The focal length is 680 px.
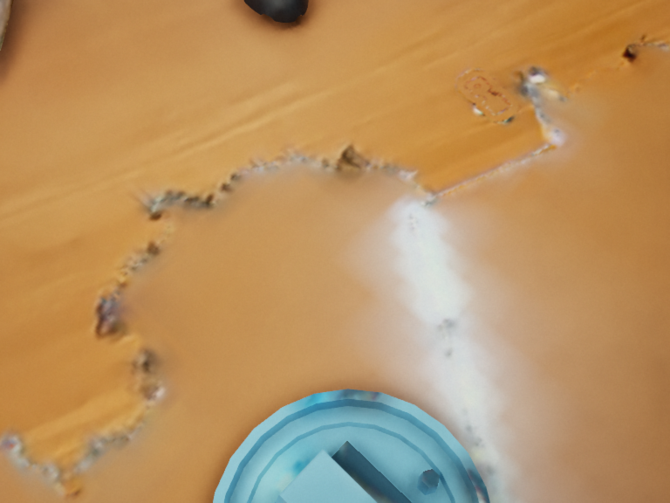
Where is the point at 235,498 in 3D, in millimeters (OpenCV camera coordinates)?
(-32, 80, 222)

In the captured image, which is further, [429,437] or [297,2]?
[297,2]

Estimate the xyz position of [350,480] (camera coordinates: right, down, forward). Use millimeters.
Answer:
(5, 71, 210)

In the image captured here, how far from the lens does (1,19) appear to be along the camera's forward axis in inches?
12.54

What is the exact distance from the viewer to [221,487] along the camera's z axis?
0.718ft

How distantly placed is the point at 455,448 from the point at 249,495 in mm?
69

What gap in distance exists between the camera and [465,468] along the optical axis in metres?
0.22

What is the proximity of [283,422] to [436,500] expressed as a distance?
0.186 ft

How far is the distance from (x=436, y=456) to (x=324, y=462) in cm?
4.1

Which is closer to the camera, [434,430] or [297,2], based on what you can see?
[434,430]

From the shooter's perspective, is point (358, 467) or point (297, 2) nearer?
point (358, 467)

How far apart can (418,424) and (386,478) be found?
0.80 inches

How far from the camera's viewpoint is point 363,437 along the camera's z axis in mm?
234

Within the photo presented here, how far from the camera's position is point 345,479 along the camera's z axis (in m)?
0.21

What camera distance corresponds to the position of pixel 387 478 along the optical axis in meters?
0.23

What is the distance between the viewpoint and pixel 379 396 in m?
0.23

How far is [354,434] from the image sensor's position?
23.4cm

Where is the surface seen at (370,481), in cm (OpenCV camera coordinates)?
(1.1, 7.4, 22.1)

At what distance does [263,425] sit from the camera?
0.750ft

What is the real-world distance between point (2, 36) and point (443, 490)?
0.28 meters

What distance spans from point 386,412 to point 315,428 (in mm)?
25
